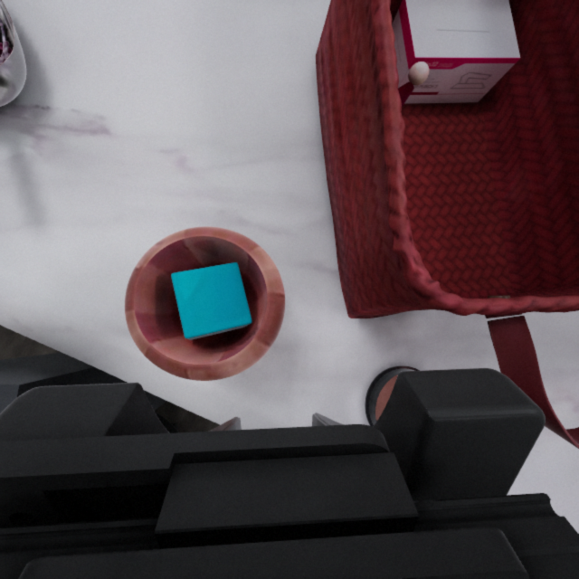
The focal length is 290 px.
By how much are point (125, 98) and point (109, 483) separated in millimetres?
422

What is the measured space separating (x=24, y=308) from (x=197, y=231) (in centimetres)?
26.0

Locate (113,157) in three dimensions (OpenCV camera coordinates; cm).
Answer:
(-19.7, -14.7, 32.7)

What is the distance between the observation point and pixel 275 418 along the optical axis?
1.028 feet

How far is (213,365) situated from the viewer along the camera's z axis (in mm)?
161

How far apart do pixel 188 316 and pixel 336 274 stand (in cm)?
20.6

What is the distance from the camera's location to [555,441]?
1.106 feet

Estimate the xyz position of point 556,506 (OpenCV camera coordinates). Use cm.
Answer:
(29.9, 24.2, 32.8)

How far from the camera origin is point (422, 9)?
1.030ft

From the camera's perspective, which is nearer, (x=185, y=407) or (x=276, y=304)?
(x=276, y=304)

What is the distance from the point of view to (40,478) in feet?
0.116

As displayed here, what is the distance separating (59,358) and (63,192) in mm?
302

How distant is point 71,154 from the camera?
32.3 cm

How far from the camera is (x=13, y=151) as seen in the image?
317 mm

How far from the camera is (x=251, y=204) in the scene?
1.105 ft

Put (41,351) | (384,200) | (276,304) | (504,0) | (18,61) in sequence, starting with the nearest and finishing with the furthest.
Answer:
(276,304), (384,200), (18,61), (504,0), (41,351)

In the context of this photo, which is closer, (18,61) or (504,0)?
(18,61)
